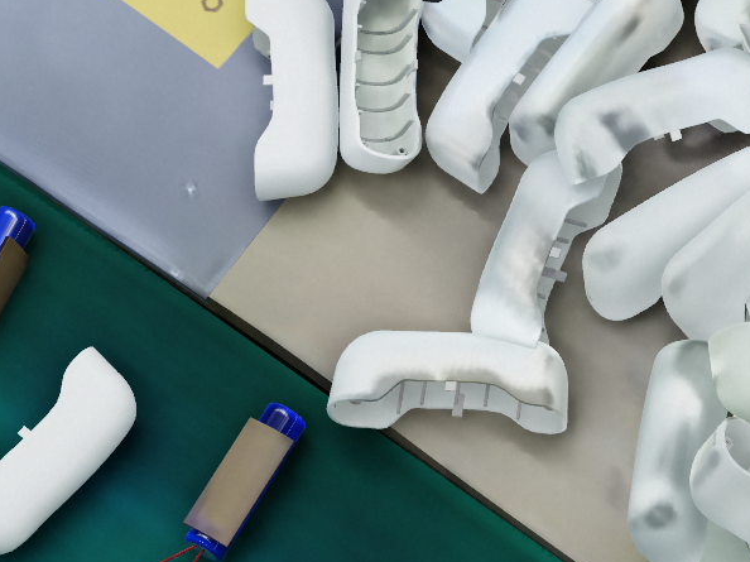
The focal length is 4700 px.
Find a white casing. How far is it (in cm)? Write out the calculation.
Location: (371, 87)
Edge pixels: (340, 56), (416, 57)
Size in pixels = √((416 − 340)² + (57 − 56)²) = 76 px
True size ≈ 3.2 cm
Distance = focal length × true size / size in pixels = 4700 × 3.2 / 76 = 197.9 cm
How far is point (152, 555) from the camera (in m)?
1.911
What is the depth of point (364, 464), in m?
1.918
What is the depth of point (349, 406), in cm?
191.6
